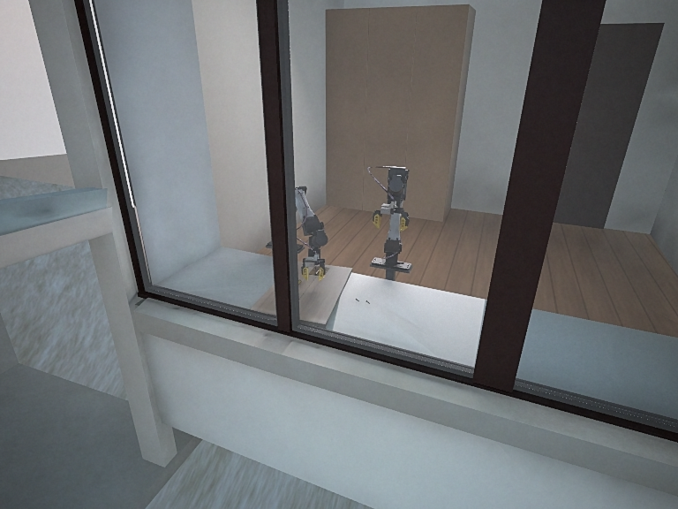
### Guess how far the surface at x=473, y=378 is from the lens. I need it in m. Number only.
1.36

### camera to the surface at x=278, y=423 distance pls
I need it in m. Number only.
1.79

### From this vantage point, how far off is the surface at x=275, y=67? I need it in m. Number only.
1.21

